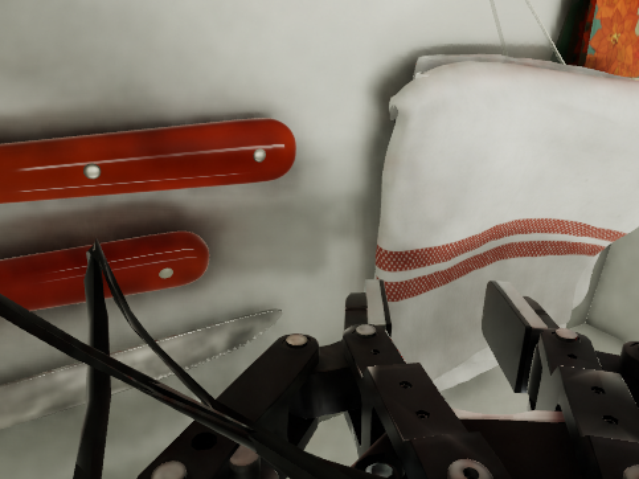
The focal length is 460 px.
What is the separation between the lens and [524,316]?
0.133 m

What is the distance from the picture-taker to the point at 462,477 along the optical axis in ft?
0.212

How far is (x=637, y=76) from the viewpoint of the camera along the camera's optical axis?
0.246 m

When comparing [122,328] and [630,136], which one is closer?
[122,328]

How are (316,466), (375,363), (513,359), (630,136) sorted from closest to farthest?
(316,466) < (375,363) < (513,359) < (630,136)

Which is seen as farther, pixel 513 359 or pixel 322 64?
pixel 322 64

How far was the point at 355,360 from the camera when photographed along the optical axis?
110 mm

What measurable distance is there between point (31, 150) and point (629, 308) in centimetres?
35.9

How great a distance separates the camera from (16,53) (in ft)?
0.409

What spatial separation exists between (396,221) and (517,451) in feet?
0.382

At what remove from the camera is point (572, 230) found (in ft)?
0.782

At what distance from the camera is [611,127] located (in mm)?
183

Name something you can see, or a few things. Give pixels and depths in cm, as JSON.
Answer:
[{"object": "red handled knife", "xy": [7, 408], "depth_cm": 14.7}]

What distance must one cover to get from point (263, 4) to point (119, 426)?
159 mm

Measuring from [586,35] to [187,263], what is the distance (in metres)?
0.204

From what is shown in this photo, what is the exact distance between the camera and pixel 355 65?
177 mm

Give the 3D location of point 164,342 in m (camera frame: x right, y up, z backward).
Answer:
(-0.056, -0.038, -0.168)

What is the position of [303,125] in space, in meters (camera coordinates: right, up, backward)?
(-0.006, 0.042, -0.174)
